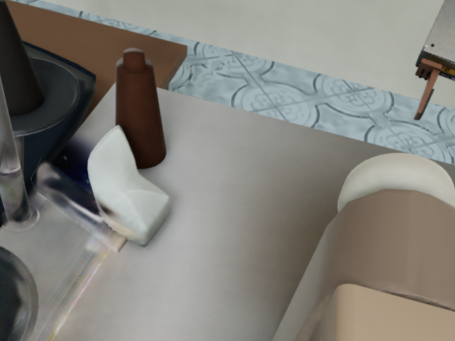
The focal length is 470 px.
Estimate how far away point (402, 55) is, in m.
1.931
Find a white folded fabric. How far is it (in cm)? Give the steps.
Position in the image: (131, 214)
Endpoints: (94, 147), (155, 234)
Size in the image = sqrt((155 - 94)**2 + (234 - 147)**2) = 106 px
Real size ~ 10.8 cm
Distance from the camera = focal length * real size / size in the image = 470 * 10.8 / 106 = 47.9 cm
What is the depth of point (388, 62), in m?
1.968
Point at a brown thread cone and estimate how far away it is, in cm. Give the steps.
Position in the image: (136, 121)
Endpoints: (126, 49), (145, 168)
Size in the image = sqrt((145 - 126)**2 + (168 - 49)**2) = 121 px
Real size ~ 13.3 cm
Distance from the camera = focal length * real size / size in the image = 470 * 13.3 / 121 = 51.7 cm
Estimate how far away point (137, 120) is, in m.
0.493
